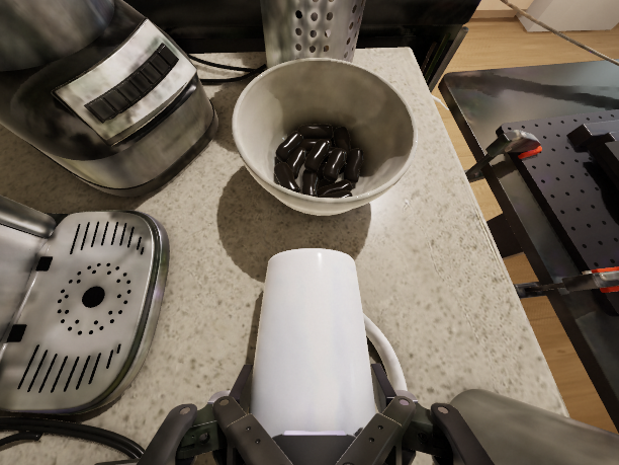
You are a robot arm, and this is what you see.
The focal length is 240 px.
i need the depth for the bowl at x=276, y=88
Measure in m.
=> 0.229m
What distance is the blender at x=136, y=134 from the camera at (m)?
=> 0.206m
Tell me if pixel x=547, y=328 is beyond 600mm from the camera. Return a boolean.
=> true
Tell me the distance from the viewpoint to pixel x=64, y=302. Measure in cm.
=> 19.4cm
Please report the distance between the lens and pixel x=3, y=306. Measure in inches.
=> 7.2in
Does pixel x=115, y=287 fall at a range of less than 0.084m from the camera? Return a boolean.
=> false
